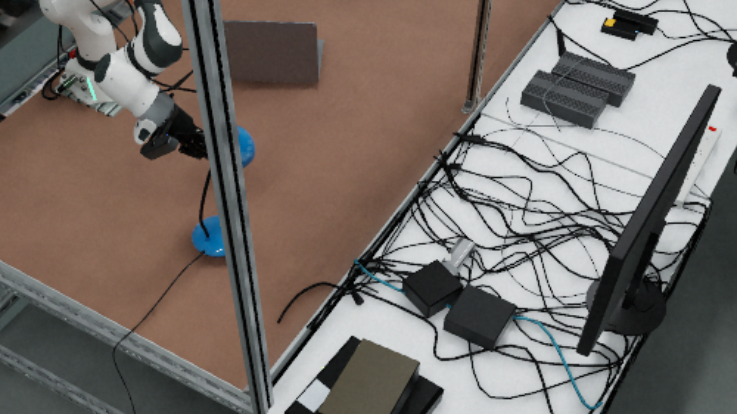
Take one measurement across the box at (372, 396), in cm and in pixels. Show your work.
Real size ~ 15.8 cm
Edges: (339, 377), (399, 411)
Size in pixels = sqrt((399 - 339)**2 + (411 - 377)**2) = 69 px
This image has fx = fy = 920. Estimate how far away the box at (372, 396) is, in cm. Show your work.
Distance from the camera = focal length * real size / size in pixels = 920 * 15.8 / 69 = 210.7 cm
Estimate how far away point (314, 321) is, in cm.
233.0
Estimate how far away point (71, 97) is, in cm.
284.2
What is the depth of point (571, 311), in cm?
234.2
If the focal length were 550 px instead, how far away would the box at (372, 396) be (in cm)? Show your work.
Distance from the camera = focal length * real size / size in pixels = 550 * 15.8 / 69 = 125.9 cm
